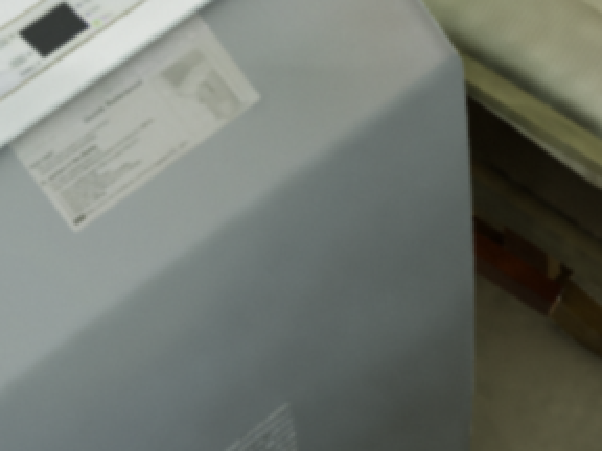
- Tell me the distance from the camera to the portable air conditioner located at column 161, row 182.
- Looking through the camera, the portable air conditioner located at column 161, row 182 is about 1.60 metres away.
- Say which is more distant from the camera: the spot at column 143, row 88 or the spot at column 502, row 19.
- Between the spot at column 143, row 88 and the spot at column 502, row 19, the more distant from the lens is the spot at column 502, row 19.
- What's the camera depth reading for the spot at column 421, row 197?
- The spot at column 421, row 197 has a depth from the camera of 1.77 metres.
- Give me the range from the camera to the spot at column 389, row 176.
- Seen from the camera, the spot at column 389, row 176 lies at a depth of 1.72 metres.
